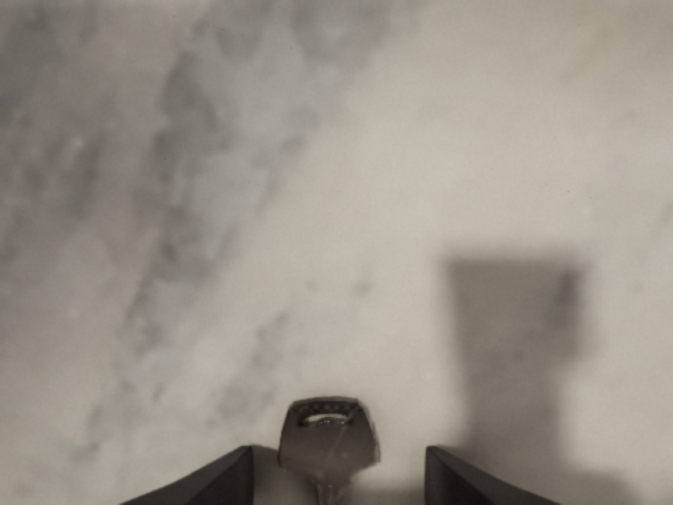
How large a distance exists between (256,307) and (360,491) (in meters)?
0.05

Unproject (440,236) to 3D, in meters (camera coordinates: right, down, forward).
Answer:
(0.024, -0.004, 0.101)

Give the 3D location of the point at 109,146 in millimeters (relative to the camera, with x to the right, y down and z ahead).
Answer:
(-50, -23, 97)

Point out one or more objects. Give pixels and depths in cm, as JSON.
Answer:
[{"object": "loose grey key", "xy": [302, 449], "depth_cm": 10.6}]

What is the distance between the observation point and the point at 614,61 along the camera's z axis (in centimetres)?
9.5

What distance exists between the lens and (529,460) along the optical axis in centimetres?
11.1

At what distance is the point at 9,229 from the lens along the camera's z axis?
0.10m

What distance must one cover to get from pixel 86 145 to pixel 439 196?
7.9 centimetres

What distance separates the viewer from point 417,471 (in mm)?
111

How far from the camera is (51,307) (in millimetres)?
103

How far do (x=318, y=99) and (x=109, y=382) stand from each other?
8.3cm

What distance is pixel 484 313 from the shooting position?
10.4 centimetres

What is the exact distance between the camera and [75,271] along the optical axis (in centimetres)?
10.1

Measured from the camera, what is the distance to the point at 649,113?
9.7 cm

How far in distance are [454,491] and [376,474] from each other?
3.2 centimetres
